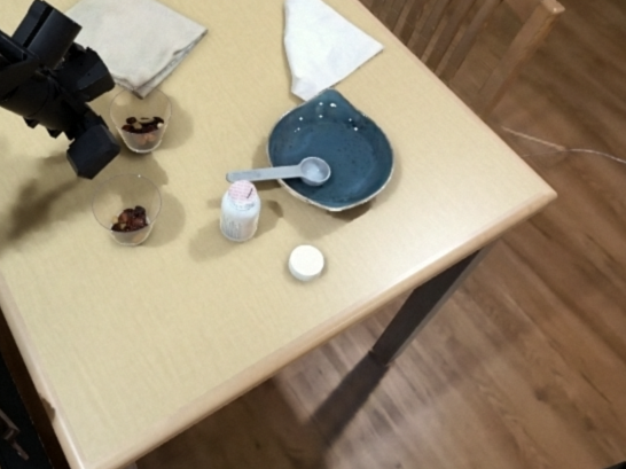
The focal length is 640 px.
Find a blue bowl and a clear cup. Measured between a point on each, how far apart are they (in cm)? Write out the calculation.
Blue bowl: pixel (361, 171), depth: about 93.3 cm
Clear cup: pixel (120, 109), depth: about 94.1 cm
Offset in the image plane: about 36.2 cm
Depth offset = 94.1 - 93.3 = 0.8 cm
Total distance = sqrt(offset in the image plane^2 + depth offset^2) = sqrt(36.2^2 + 0.8^2) = 36.2 cm
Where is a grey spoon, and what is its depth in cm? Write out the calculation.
Location: (320, 174)
Edges: (233, 171), (329, 171)
Size in the image = 329 - 233 = 96 px
Physical size: about 14.1 cm
Distance = focal length * physical size / size in the image = 640 * 14.1 / 96 = 94.0 cm
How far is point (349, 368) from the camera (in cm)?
155.1
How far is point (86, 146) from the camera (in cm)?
78.3
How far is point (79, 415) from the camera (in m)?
0.738
